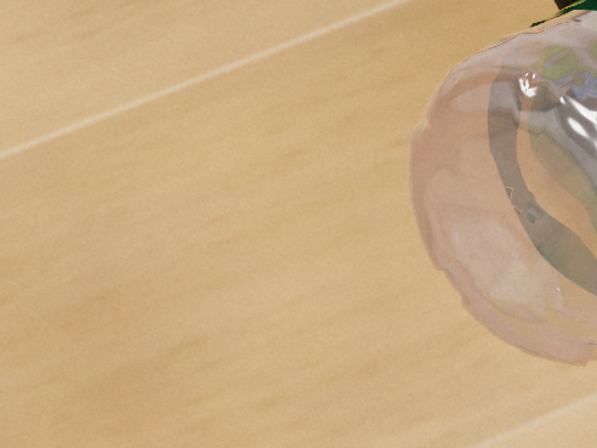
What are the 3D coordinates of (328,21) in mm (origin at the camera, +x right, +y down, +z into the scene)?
(8, -53, 971)

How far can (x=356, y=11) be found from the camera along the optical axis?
97.3 cm

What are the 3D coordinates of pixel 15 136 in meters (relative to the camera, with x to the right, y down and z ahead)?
(-0.072, -0.022, 0.947)

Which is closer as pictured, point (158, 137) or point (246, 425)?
point (246, 425)

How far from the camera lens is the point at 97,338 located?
2.952 feet

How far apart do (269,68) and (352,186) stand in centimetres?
4.7

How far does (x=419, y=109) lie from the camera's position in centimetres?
94.7

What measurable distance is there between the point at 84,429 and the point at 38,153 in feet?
0.302

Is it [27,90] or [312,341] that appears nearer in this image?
[312,341]

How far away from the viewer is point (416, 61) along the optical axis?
959 millimetres

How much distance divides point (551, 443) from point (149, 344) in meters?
0.101

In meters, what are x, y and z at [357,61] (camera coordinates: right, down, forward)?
(0.015, -0.042, 0.960)

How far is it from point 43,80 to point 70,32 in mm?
19

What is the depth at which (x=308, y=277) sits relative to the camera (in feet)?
2.986

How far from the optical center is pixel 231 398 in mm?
885

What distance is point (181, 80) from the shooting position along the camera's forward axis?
958 millimetres

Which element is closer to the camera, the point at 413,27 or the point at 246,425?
the point at 246,425

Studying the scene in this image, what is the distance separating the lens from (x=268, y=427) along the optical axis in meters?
0.878

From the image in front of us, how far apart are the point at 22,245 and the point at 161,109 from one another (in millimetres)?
56

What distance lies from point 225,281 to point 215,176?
0.035 meters

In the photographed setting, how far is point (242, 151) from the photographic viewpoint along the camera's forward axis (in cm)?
94.0
